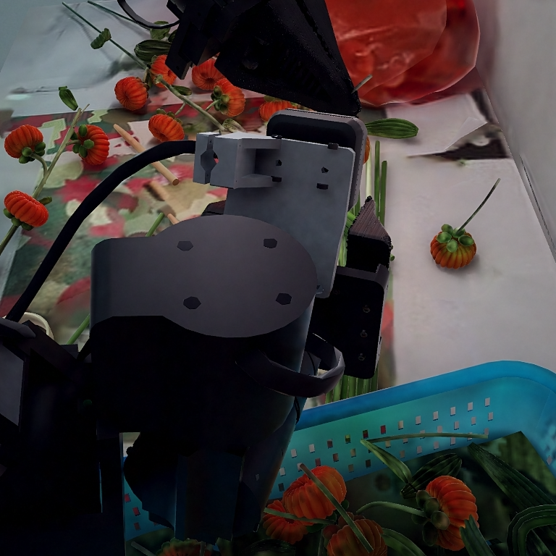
Which has the lower depth value, the spot at [62, 390] or the orange flowers at [158, 72]?
=> The spot at [62, 390].
Which has the lower depth value, the flower stem at [93, 146] or the leaf at [520, 497]?
=> The leaf.
Which has the lower depth value, the spot at [388, 29] or the spot at [256, 295]?
=> The spot at [256, 295].
